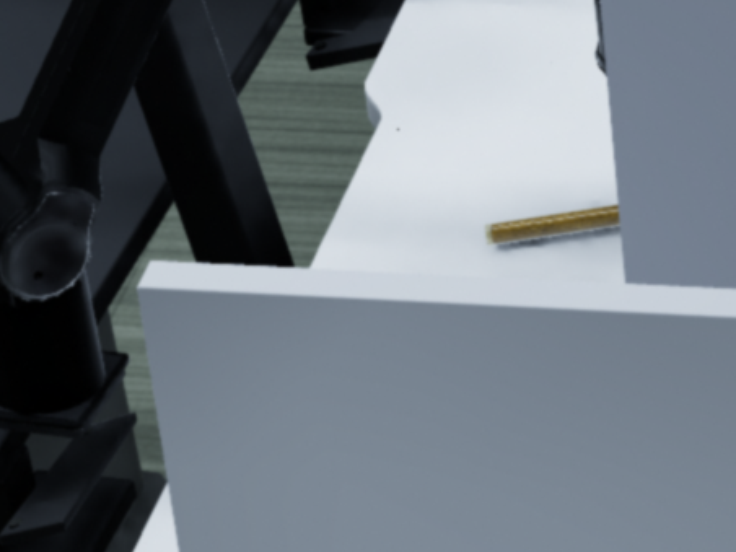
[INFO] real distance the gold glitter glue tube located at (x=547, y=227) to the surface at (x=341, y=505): 1.2 m
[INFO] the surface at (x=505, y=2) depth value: 3.3 m
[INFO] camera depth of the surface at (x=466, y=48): 3.2 m
